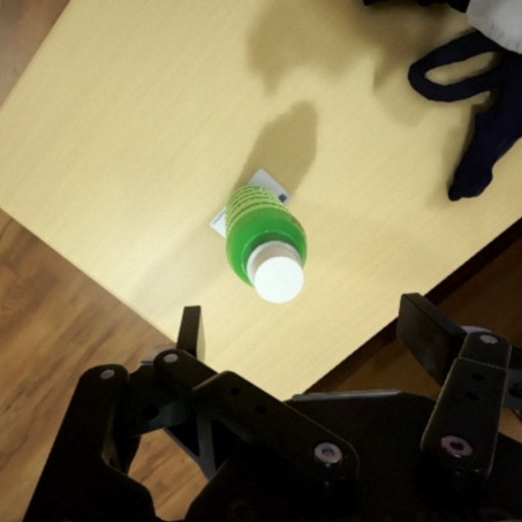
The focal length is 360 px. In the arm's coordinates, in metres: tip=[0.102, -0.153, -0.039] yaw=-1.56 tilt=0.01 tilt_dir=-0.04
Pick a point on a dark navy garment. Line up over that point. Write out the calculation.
Dark navy garment: at (512, 99)
Spot straight below the gripper: (281, 274)
Error right in the picture: about 0.247 m
Error up in the picture: about 0.095 m
Picture right, in the arm's axes = (cos(yaw), sin(yaw)) = (cos(-1.56), sin(-1.56)) = (0.011, -1.000)
Picture up, in the arm's axes = (-sin(yaw), cos(yaw)) = (1.000, 0.011)
Move = error right * picture right + error up * picture up = 0.247 * (0.011, -1.000) + 0.095 * (1.000, 0.011) = (0.098, -0.246) m
New position = tip + move = (0.102, -0.153) + (0.098, -0.246) = (0.200, -0.399) m
Distance to move = sqrt(0.098^2 + (-0.246)^2) = 0.265 m
Lined up to begin with (within 0.02 m)? 0.265 >= 0.02, so no
